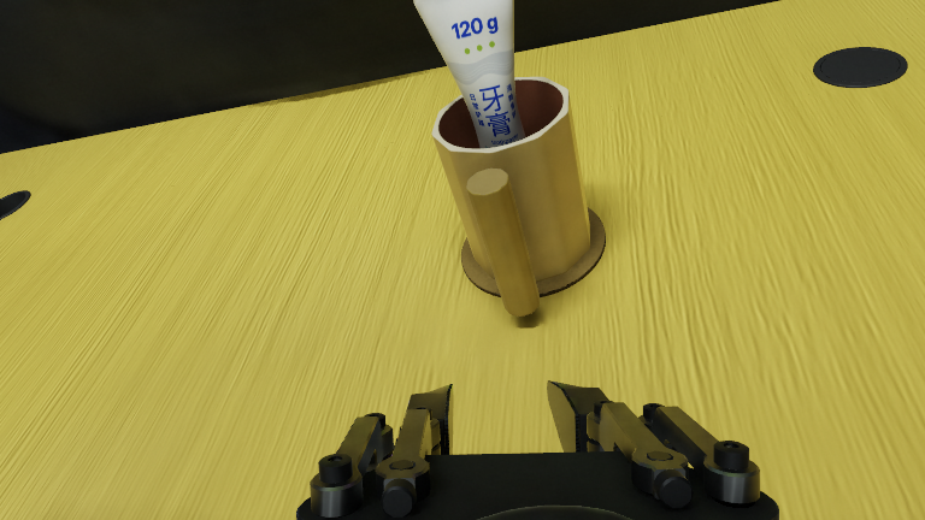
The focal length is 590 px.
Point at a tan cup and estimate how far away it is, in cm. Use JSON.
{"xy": [513, 220], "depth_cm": 30.2}
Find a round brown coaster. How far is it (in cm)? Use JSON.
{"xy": [595, 232], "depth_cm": 39.6}
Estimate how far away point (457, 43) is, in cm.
31.3
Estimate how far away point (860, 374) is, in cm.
28.1
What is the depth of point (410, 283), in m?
0.414
